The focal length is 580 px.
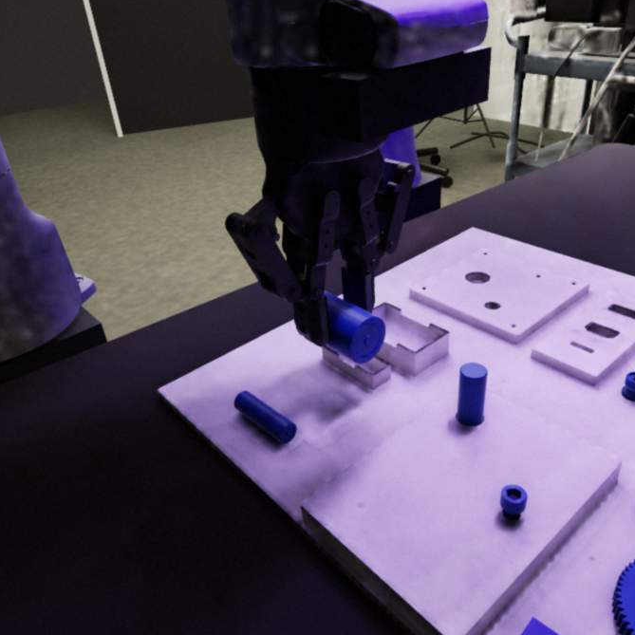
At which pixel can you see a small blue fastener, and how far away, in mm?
(517,501), 287 mm

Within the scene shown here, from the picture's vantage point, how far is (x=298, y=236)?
1.146 ft

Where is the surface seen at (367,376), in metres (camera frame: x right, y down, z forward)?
(0.036, 0.042, 0.410)

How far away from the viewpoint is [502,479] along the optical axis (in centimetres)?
31.8

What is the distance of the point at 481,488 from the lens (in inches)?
12.37

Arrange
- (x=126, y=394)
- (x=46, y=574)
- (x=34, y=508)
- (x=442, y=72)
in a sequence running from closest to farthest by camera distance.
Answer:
(x=442, y=72), (x=46, y=574), (x=34, y=508), (x=126, y=394)

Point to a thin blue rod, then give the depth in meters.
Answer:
(261, 419), 0.378 meters

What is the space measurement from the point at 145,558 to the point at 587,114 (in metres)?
1.624

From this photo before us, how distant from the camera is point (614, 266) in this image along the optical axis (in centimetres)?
54.9

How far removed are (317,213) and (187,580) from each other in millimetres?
210

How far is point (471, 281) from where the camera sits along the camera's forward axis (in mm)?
515

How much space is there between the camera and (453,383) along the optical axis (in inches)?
16.19

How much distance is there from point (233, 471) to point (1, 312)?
0.857ft

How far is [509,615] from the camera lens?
0.268m

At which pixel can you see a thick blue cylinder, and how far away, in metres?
[348, 323], 0.370 metres

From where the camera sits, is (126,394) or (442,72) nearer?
(442,72)

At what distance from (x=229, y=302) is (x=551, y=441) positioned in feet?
1.039

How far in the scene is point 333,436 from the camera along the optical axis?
376 millimetres

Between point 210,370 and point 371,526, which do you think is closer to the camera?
point 371,526

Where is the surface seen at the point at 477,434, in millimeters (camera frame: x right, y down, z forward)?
(97, 70, 349)
